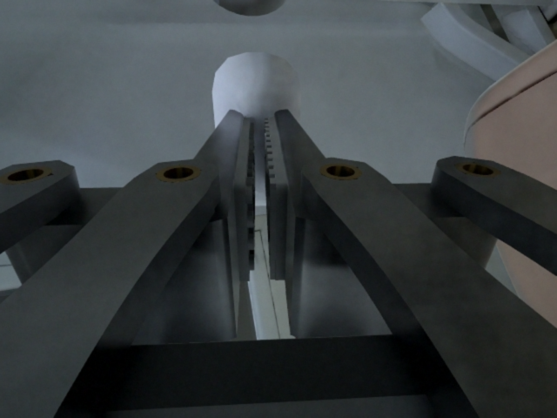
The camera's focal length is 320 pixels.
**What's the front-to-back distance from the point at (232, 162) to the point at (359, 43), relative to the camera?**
about 94.5 centimetres

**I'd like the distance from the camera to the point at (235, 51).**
about 90.4 centimetres

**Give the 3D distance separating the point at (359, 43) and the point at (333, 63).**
about 13.3 centimetres

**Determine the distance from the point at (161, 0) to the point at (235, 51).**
about 26.3 centimetres

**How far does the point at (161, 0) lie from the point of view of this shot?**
about 91.7 centimetres

